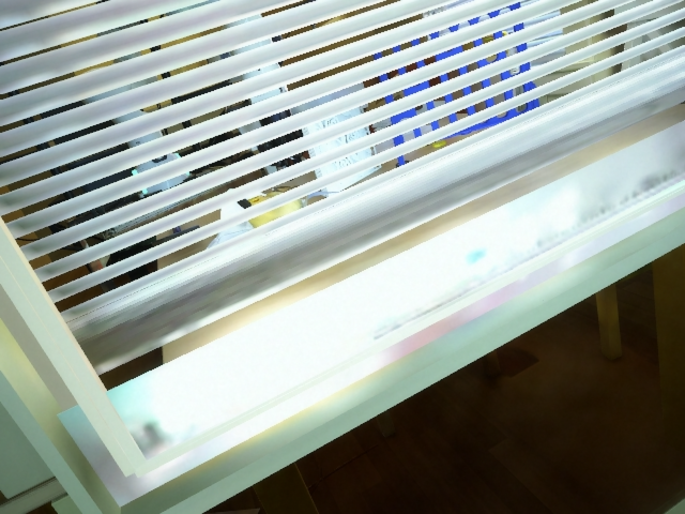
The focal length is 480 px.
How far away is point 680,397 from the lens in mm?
977

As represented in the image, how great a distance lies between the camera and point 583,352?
1409mm

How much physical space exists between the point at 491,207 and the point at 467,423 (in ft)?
2.779

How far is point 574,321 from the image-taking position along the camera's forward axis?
1551mm

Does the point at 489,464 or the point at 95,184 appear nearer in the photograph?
the point at 489,464

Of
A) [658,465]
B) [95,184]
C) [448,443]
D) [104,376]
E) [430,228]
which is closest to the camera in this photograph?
[430,228]

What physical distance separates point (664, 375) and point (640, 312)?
57.4cm

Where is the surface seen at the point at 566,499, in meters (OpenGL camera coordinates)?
(0.483, -0.522, -1.024)

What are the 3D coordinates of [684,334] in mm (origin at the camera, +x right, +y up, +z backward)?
(650, -147, -903)

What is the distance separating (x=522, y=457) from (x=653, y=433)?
0.299m

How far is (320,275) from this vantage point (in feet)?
2.028

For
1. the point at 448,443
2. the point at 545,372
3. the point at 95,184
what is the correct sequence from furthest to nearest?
the point at 95,184
the point at 545,372
the point at 448,443

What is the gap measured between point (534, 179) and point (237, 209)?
54.5 cm

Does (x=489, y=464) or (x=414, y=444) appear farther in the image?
(x=414, y=444)

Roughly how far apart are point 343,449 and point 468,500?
0.391 meters

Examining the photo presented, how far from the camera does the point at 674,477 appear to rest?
3.269ft

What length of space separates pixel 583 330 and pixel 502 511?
2.277 ft

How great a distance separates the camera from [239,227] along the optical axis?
926 mm

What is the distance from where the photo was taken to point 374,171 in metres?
1.042

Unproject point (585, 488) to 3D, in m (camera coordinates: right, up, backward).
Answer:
(0.529, -0.503, -1.032)

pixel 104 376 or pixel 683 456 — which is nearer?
pixel 683 456

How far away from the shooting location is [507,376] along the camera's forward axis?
4.652 feet

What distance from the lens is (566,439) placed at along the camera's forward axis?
1159 millimetres
